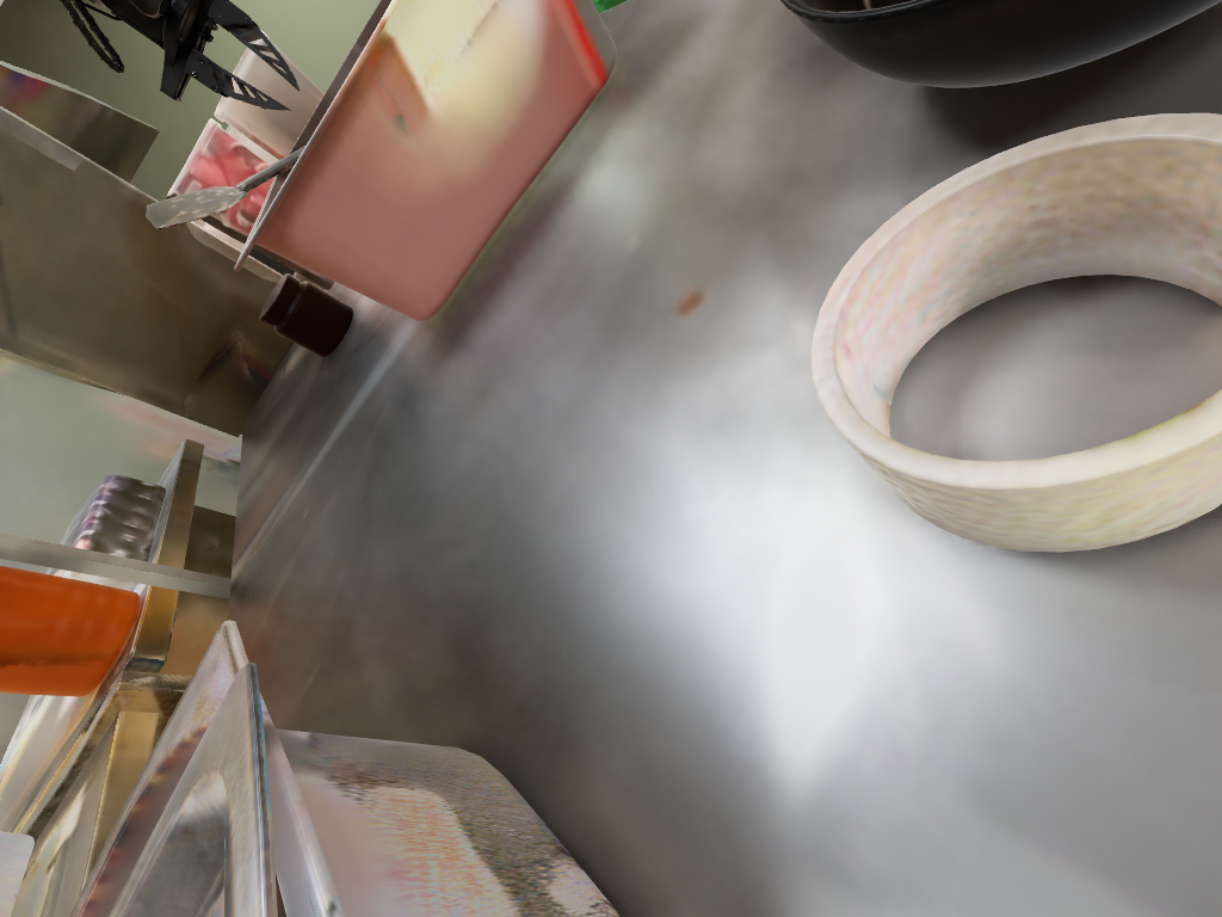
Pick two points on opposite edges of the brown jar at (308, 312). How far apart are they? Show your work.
Actual size ≈ 8.1 cm
Edge pixels: (292, 341), (322, 289)
Apparent size = √((322 − 292)² + (341 − 289)²) = 60 px
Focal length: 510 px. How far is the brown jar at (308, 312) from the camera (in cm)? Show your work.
Depth = focal length × actual size / apparent size = 510 × 8.1 / 60 = 68.8 cm
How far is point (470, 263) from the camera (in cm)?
47.2
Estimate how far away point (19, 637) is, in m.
0.614
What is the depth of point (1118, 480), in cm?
9.1
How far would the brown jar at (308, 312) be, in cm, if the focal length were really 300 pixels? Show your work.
Depth = focal length × actual size / apparent size = 300 × 8.1 / 60 = 40.5 cm
